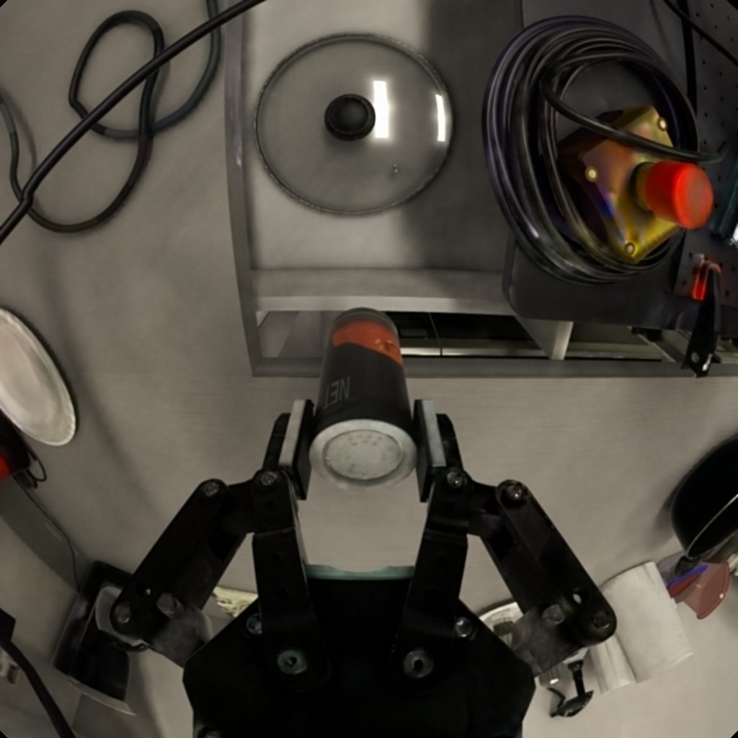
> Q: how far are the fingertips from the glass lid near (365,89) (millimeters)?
About 380 millimetres from the glass lid near (365,89).
